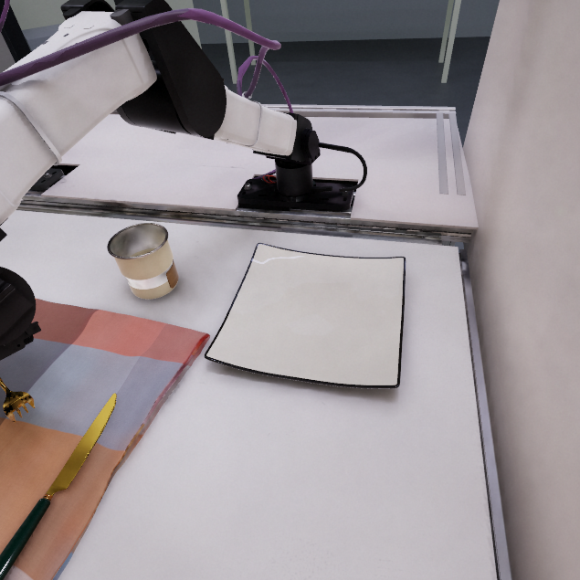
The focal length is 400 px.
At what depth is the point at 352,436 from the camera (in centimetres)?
40.1

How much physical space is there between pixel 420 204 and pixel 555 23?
308mm

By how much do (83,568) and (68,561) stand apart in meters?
0.016

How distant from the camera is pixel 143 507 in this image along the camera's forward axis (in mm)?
365

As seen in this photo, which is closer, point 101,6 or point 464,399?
point 101,6

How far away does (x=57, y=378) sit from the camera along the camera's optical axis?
474mm

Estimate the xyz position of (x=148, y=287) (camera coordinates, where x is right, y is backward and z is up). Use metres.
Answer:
(-0.191, -0.548, 0.004)

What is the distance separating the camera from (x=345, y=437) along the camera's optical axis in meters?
0.400

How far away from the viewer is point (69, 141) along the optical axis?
29.6 centimetres

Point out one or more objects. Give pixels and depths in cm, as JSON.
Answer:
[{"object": "knife", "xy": [71, 469], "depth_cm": 38.9}, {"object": "cream cup", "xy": [136, 253], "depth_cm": 58.3}, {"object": "white square plate", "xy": [281, 319], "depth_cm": 51.3}, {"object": "fork", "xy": [9, 407], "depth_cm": 38.2}]

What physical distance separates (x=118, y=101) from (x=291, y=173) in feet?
1.206

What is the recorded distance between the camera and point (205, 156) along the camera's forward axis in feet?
2.881

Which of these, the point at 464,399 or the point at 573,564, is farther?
the point at 464,399

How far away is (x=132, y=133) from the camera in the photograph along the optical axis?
3.295 feet

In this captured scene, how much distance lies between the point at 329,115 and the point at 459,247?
1.044m

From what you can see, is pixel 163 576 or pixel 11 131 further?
pixel 163 576

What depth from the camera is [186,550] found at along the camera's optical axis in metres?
0.338

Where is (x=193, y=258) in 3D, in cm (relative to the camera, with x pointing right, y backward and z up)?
(-15.0, -62.8, 4.8)
